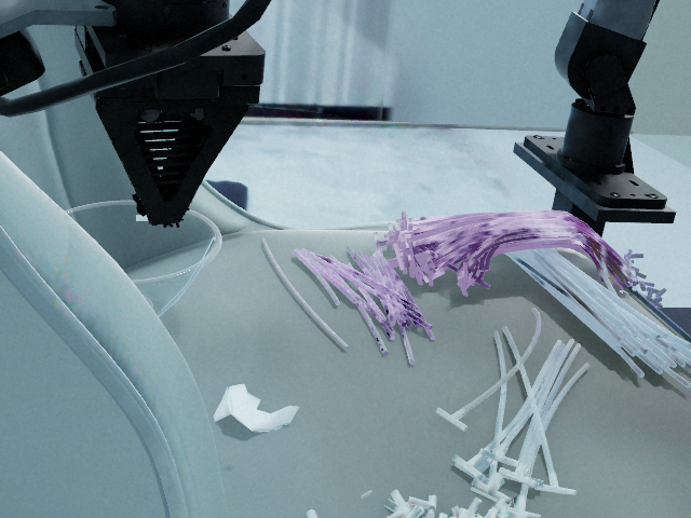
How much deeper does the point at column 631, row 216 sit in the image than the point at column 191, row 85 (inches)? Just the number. 17.6
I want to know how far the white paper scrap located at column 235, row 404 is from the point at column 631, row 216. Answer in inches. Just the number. 19.8
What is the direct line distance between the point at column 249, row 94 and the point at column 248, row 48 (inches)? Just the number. 0.8
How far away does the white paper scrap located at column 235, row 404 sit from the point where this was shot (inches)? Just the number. 16.4
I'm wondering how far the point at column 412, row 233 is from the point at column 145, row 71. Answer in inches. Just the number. 12.7
